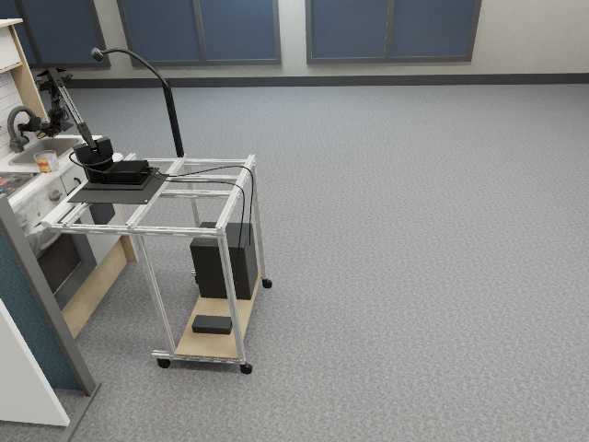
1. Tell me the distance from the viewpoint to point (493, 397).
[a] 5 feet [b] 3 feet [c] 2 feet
[a]
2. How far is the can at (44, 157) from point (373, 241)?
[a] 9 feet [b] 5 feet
[b]
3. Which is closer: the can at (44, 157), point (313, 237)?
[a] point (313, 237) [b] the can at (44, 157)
[b]
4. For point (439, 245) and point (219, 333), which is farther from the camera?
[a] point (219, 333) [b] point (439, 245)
[b]
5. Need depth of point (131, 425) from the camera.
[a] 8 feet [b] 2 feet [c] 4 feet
[c]
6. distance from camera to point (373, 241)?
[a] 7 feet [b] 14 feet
[a]
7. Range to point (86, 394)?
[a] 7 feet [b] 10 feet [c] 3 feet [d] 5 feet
[d]
